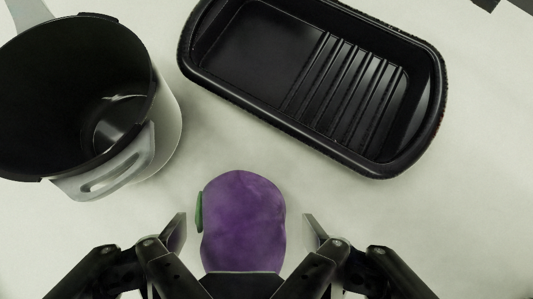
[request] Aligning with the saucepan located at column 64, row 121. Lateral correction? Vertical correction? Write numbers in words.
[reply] Left one hundred sixty-four millimetres and up seventy-seven millimetres.
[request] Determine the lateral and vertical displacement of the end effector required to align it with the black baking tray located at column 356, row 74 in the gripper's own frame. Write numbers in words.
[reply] Right one hundred twenty-one millimetres and up one hundred twenty-seven millimetres.
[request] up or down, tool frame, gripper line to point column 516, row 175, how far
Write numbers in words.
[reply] Up twenty-five millimetres.
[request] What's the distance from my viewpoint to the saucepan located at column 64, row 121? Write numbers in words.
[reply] One hundred eighty-seven millimetres.
